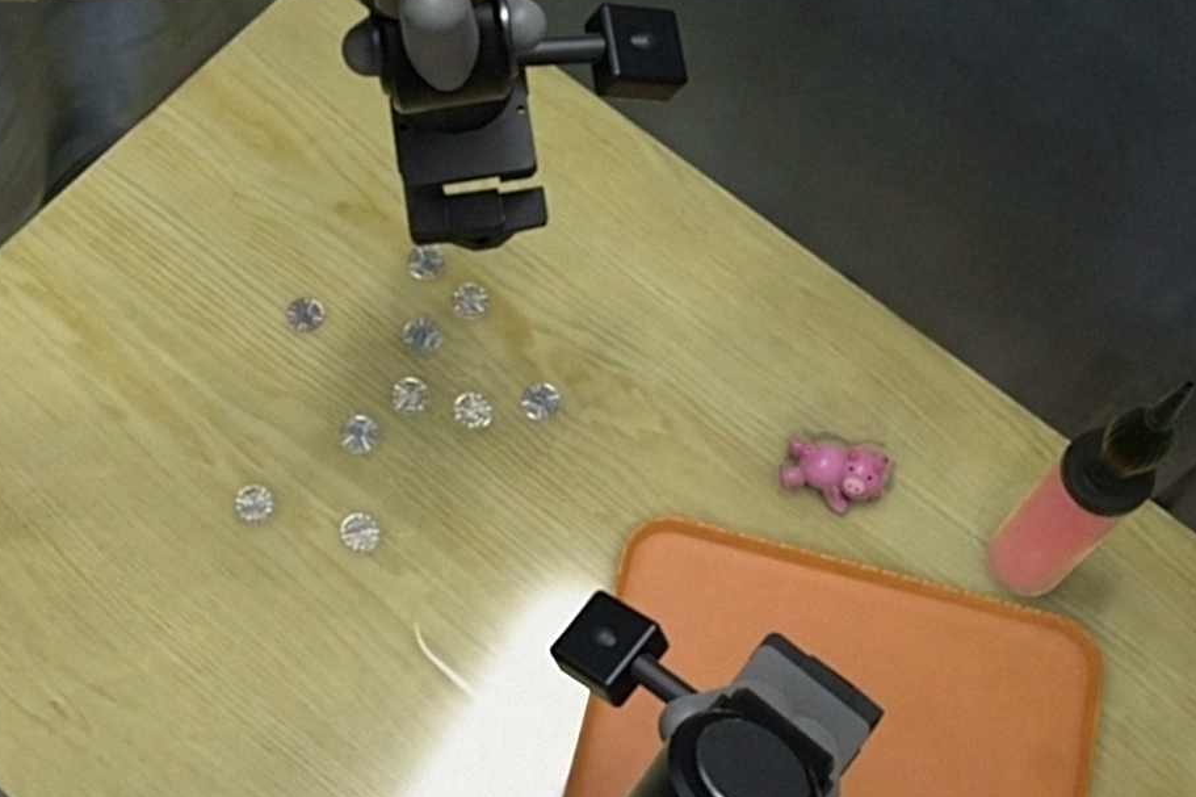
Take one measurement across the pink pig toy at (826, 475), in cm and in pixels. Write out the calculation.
Physical size ≈ 6.4 cm
Opposite edges: (778, 466), (880, 485)
Apparent size = √((880 − 778)² + (485 − 466)²) = 104 px
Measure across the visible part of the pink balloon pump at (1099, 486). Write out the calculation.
Physical size ≈ 4.8 cm
Opposite edges: (1064, 450), (1128, 515)
Apparent size = √((1128 − 1064)² + (515 − 450)²) = 91 px
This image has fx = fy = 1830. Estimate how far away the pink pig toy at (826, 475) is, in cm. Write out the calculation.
Depth = focal length × physical size / apparent size = 1830 × 6.4 / 104 = 112.6 cm
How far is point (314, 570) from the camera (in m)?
1.132
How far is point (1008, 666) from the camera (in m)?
1.120
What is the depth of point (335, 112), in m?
1.274
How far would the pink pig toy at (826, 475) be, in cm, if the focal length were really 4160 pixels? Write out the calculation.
Depth = focal length × physical size / apparent size = 4160 × 6.4 / 104 = 256.0 cm
